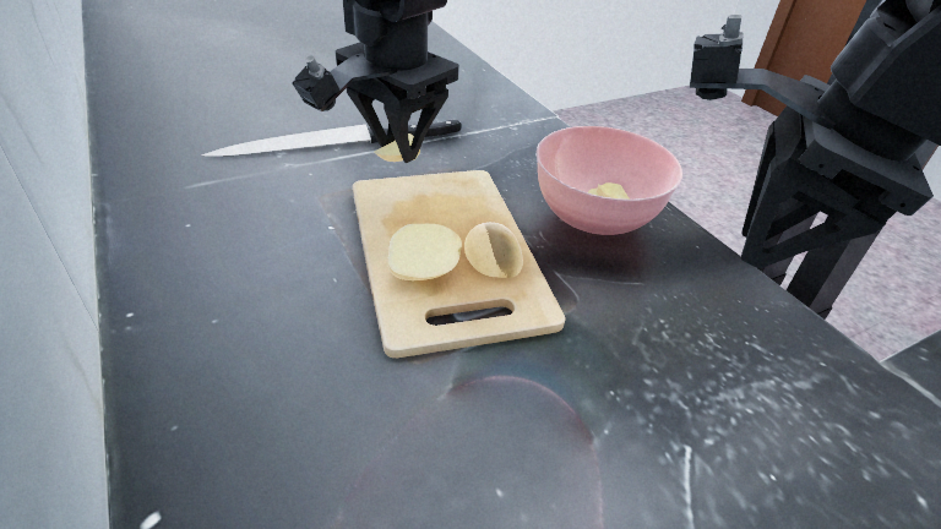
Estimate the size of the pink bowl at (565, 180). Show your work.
Actual size ≈ 14.3 cm
Opposite edges: (539, 180), (680, 180)
Size in pixels = 680 − 539 = 141 px
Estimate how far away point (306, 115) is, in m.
0.787
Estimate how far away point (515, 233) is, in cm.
59.4
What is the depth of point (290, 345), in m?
0.475
